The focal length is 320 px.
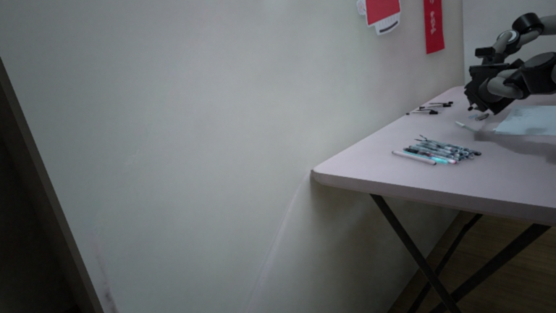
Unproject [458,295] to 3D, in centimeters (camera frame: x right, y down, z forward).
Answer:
(46.1, 35.6, 81.0)

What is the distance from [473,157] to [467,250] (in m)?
1.054

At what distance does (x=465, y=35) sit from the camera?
168.3cm

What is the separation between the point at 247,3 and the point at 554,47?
1.560 metres

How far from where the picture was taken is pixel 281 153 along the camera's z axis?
31.16 inches

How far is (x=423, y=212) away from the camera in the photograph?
4.849 feet

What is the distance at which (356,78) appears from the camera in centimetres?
100.2

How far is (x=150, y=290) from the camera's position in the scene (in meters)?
0.578

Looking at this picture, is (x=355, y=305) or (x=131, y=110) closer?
(x=131, y=110)

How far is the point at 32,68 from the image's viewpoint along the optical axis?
437 mm

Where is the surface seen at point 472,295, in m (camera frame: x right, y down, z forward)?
(0.787, 0.564, 1.284)

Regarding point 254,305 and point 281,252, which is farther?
point 281,252

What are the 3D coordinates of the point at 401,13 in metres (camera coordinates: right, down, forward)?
(0.459, -0.532, 1.180)

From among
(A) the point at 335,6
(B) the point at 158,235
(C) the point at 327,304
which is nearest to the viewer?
(B) the point at 158,235

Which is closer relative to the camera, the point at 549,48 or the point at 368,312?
the point at 368,312

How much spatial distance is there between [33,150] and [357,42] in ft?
2.874

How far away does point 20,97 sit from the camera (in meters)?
0.430

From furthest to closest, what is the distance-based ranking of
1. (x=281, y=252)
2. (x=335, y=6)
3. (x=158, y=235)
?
(x=335, y=6)
(x=281, y=252)
(x=158, y=235)

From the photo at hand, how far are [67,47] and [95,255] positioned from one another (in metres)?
0.322

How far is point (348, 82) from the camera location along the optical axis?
97.2cm

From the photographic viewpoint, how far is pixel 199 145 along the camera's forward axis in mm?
627

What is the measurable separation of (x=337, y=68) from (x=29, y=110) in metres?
0.739

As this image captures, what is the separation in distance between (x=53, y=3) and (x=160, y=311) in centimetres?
53.5
